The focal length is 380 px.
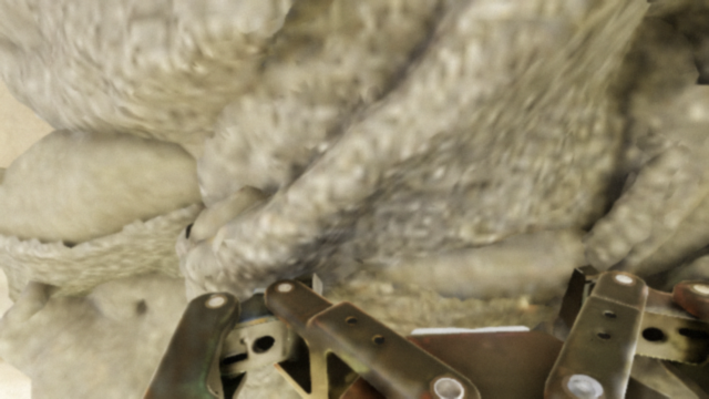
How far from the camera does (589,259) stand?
0.13 metres

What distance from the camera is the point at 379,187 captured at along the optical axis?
9.5 cm

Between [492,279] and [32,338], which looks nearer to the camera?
[492,279]

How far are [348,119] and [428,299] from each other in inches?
2.68

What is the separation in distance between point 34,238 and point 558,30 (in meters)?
0.19

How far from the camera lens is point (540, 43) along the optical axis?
7.3 cm

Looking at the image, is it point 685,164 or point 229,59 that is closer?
point 229,59

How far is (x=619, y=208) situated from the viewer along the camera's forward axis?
12.2cm

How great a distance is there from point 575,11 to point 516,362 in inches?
2.85

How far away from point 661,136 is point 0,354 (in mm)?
312

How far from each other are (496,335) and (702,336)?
62mm

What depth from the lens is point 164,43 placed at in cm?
8.4

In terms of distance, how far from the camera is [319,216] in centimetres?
9.7

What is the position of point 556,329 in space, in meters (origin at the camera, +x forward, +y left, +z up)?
(0.139, -0.073, -0.047)

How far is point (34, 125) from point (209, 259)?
23.1 cm

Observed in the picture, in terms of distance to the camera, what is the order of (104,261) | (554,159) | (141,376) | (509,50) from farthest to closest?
1. (141,376)
2. (104,261)
3. (554,159)
4. (509,50)

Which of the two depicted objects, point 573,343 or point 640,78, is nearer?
point 573,343

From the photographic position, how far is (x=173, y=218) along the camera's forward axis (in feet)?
0.49

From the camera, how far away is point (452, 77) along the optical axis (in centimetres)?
7.5

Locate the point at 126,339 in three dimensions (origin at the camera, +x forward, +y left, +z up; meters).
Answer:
(0.207, 0.123, -0.076)

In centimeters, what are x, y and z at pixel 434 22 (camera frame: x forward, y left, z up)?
(8.5, -1.8, 3.9)

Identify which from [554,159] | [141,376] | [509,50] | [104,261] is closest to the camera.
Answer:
[509,50]

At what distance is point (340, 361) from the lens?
0.10 metres
